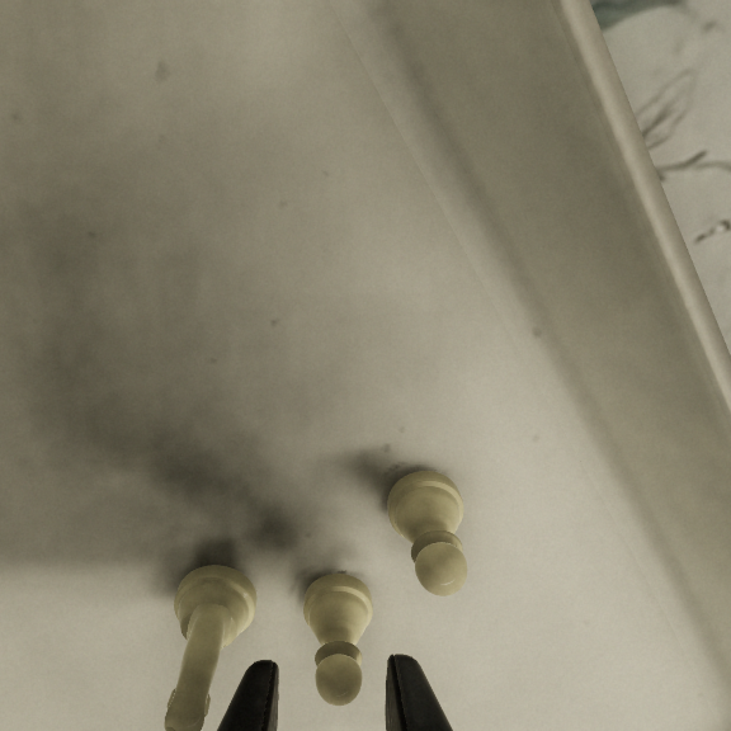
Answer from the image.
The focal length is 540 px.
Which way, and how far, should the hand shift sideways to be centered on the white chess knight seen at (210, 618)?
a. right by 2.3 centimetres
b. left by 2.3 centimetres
b
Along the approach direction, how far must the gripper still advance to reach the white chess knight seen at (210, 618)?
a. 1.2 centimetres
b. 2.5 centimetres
a
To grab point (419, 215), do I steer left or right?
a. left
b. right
b
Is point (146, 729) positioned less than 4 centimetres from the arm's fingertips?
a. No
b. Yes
a
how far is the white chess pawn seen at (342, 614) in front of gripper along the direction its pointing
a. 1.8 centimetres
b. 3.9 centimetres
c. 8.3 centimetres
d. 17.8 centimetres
a
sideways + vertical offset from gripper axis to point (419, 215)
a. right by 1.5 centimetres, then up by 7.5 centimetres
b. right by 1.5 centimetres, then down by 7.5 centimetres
a
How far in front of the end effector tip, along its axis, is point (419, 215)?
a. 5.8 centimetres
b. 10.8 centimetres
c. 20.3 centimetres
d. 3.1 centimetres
d
